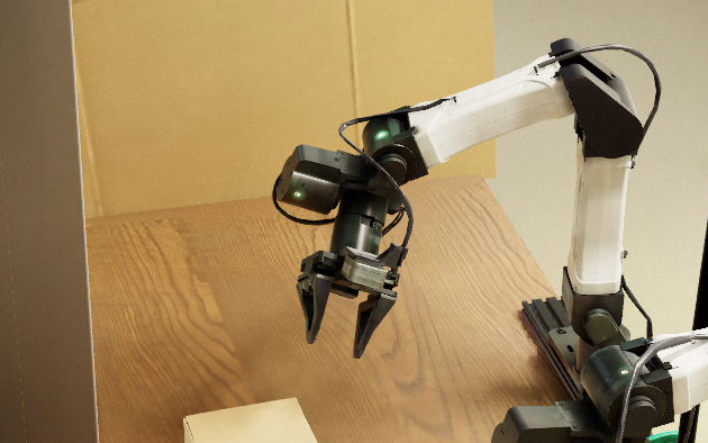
[request] Does the surface at [682, 430] or the surface at [480, 69] sit farther from the camera? Answer in a sentence.
[reply] Of the surface at [682, 430] and the surface at [480, 69], the one sitting further away is the surface at [480, 69].
[request] So how far is the surface at [471, 1] from the surface at [480, 69]? Answer in a sentence.
[reply] The distance of the surface at [471, 1] from the surface at [480, 69] is about 0.11 metres.
[request] which of the surface at [531, 119] and the surface at [471, 1] does the camera see from farther away
Answer in a sentence.
[reply] Given the surface at [531, 119] and the surface at [471, 1], the farther one from the lens is the surface at [471, 1].
[request] From where this photo was taken, how far away is the surface at [124, 276]? Answer in a sentence.
[reply] From the look of it, the surface at [124, 276] is 2.81 metres from the camera.
